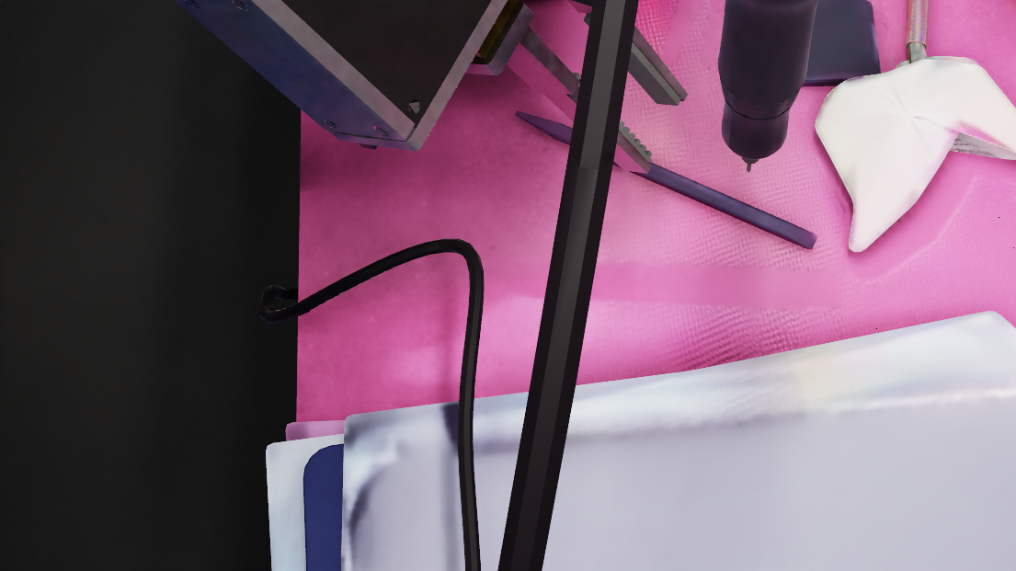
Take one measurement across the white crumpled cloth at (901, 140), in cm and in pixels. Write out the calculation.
Actual size ≈ 7.8 cm
Opposite edges: (838, 173), (1000, 90)
Size in pixels = sqrt((1000 - 838)^2 + (173 - 90)^2) = 182 px
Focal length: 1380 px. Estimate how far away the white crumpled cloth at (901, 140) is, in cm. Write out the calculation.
Distance = focal length * actual size / size in pixels = 1380 * 7.8 / 182 = 59.1 cm
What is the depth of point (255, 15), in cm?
38.7
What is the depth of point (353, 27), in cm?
40.3
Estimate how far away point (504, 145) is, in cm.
59.2
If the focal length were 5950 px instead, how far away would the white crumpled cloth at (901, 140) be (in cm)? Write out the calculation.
Distance = focal length * actual size / size in pixels = 5950 * 7.8 / 182 = 255.0 cm
